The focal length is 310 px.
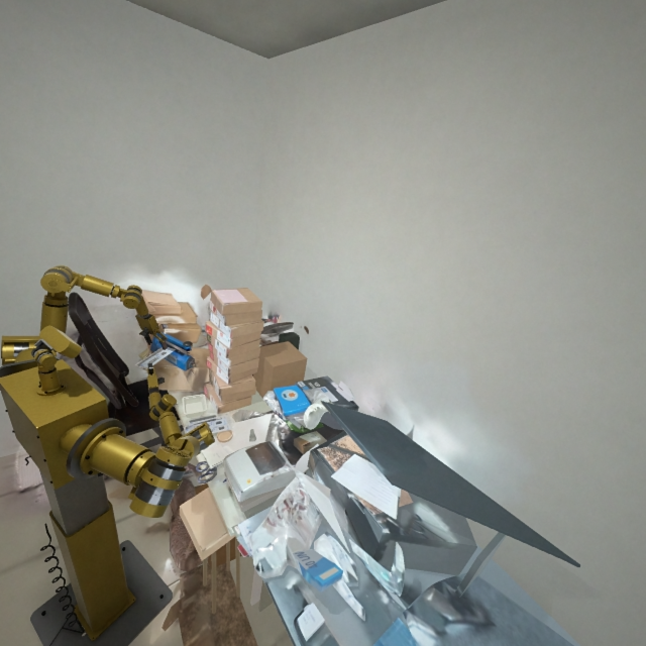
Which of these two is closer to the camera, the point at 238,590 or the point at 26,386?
the point at 26,386

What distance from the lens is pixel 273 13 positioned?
1.449 meters

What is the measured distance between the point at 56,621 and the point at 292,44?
124.07 inches

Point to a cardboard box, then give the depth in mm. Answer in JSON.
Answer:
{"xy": [240, 298], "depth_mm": 1630}

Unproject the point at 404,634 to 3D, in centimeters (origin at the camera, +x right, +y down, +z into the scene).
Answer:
(25.7, 98.4, 98.8)

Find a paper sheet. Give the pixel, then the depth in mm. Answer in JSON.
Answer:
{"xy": [383, 496], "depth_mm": 1194}

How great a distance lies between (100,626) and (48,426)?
49.76 inches

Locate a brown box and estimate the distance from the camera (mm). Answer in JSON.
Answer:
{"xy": [203, 533], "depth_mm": 1248}

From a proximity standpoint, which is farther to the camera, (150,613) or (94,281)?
(150,613)

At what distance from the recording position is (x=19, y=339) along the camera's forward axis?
1.227 metres

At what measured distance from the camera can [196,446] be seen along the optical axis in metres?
1.057

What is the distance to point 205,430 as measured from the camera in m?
1.214

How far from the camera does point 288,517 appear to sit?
118.6cm

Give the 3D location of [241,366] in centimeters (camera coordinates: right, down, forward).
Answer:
(-45.4, 24.5, 174.8)

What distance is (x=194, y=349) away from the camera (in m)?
2.081

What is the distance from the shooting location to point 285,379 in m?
1.896

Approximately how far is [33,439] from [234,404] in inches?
38.25

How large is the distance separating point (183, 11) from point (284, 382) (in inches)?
79.86

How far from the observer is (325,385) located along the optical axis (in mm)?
1751

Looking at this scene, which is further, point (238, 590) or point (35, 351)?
point (238, 590)
